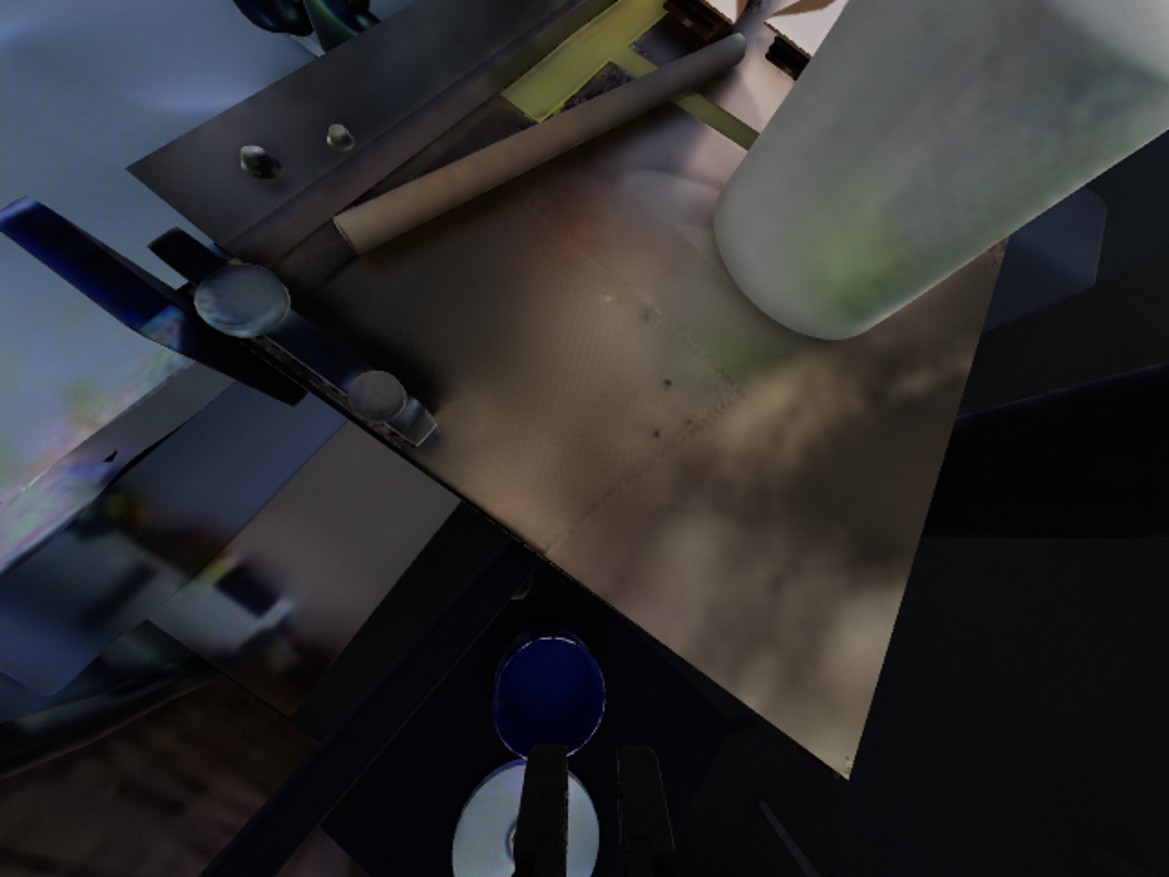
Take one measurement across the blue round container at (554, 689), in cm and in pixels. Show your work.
Real size ≈ 12.4 cm
Edge pixels: (493, 691), (604, 691)
Size in pixels = 604 - 493 = 111 px
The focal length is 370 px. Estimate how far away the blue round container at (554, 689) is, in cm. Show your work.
Distance from the camera = focal length * real size / size in pixels = 370 * 12.4 / 111 = 41.3 cm
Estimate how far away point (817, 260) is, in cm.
13.9
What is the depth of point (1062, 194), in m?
0.107
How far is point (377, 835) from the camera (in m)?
0.385
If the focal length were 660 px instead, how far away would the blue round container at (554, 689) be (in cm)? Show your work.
Distance from the camera = focal length * real size / size in pixels = 660 * 12.4 / 111 = 73.7 cm
